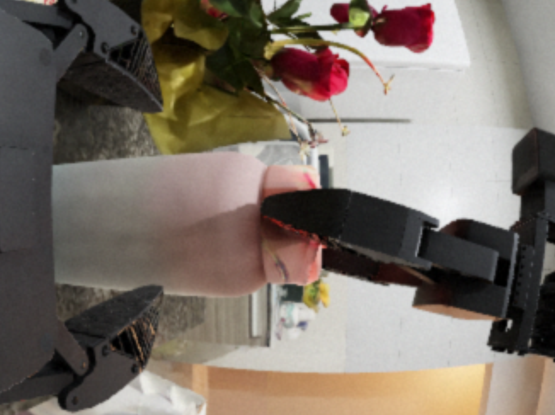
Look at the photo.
Question: Are the jaws nearer the red rose bouquet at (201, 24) or the surface at (113, 142)?
Answer: The red rose bouquet

Question: To grab the surface at (266, 114), do I steer left or right?
Answer: Right

Question: After a 8.3 inches push forward along its pointing axis, is the end effector still shy of the surface at (266, 114)? (Y/N)
Answer: N

